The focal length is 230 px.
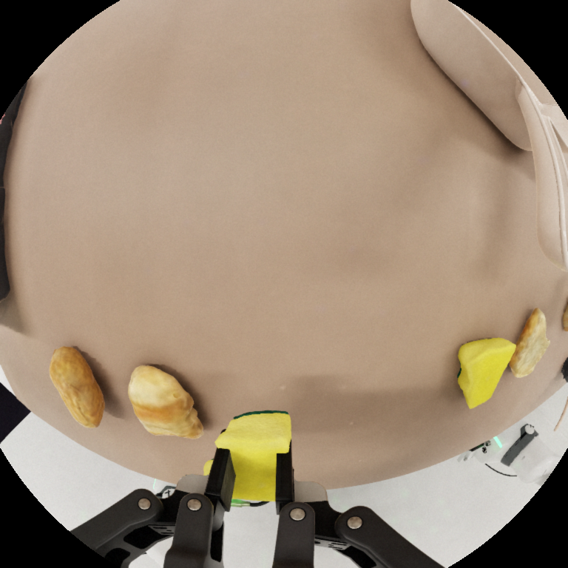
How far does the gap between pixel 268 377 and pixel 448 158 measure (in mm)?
207

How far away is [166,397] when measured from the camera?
5.18 inches

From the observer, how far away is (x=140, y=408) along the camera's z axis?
0.418ft

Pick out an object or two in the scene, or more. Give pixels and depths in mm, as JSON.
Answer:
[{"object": "cream food chunk", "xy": [528, 353], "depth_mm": 136}]

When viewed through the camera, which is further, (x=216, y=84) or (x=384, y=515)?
(x=384, y=515)

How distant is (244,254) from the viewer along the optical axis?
13.1 centimetres

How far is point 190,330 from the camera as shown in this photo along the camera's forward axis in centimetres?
14.3

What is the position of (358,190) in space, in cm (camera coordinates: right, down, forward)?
(4.4, -5.6, 12.2)

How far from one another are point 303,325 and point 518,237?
22.0cm

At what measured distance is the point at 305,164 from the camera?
118mm

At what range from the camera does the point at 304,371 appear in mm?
152

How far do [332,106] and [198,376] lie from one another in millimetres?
208

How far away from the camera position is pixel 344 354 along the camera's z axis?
5.86 inches

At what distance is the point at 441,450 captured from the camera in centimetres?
19.7

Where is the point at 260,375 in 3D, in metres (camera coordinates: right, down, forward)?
(-0.017, 0.066, 0.153)

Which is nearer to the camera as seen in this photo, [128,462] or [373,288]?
[373,288]

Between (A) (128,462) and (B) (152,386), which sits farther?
(A) (128,462)

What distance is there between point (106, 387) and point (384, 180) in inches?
11.61
